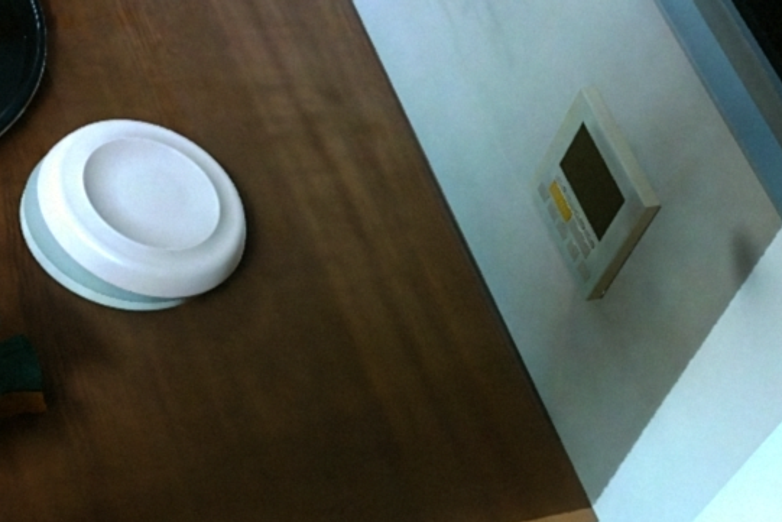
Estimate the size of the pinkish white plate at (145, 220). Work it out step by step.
Physical size: about 18.2 cm
Edges: (44, 159), (241, 257)
Apparent size = sqrt((241 - 44)^2 + (257 - 159)^2) = 220 px
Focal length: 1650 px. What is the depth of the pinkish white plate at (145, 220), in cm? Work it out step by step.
Depth = focal length * physical size / apparent size = 1650 * 18.2 / 220 = 136.5 cm
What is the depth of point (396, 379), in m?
1.41
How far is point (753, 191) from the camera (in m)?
1.14
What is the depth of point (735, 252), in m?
1.17
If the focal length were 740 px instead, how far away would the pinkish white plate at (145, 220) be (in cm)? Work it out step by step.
Depth = focal length * physical size / apparent size = 740 * 18.2 / 220 = 61.2 cm
